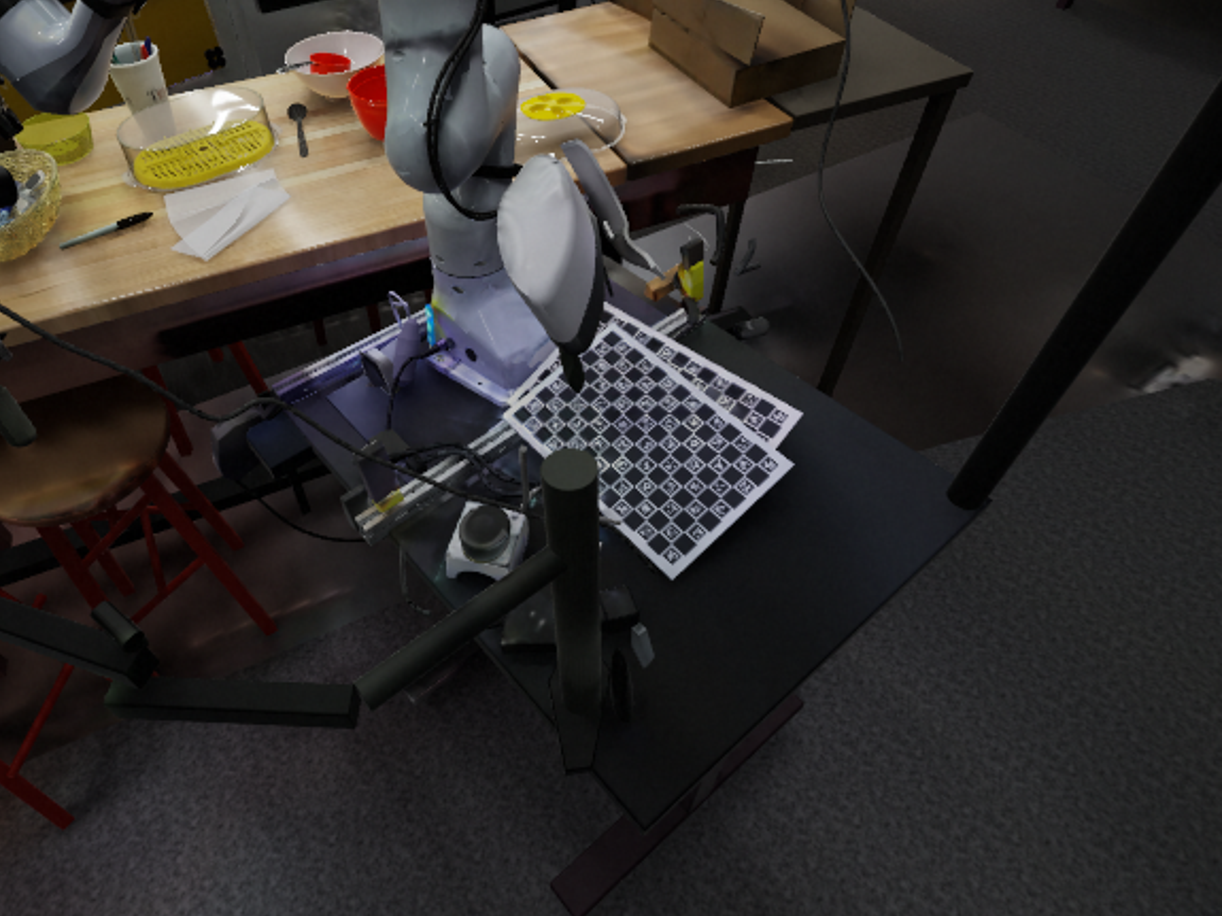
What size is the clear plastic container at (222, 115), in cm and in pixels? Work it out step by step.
Actual size: about 23.2 cm
Edge pixels: (127, 161), (267, 114)
Apparent size = sqrt((267 - 127)^2 + (161 - 114)^2) = 148 px
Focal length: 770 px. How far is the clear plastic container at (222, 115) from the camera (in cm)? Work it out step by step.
Distance from the camera = focal length * actual size / apparent size = 770 * 23.2 / 148 = 120.7 cm
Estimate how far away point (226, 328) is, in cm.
120.7
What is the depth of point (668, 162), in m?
1.247
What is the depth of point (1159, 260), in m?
0.633
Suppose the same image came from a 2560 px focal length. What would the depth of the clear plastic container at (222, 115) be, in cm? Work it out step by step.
Distance from the camera = focal length * actual size / apparent size = 2560 * 23.2 / 148 = 401.3 cm
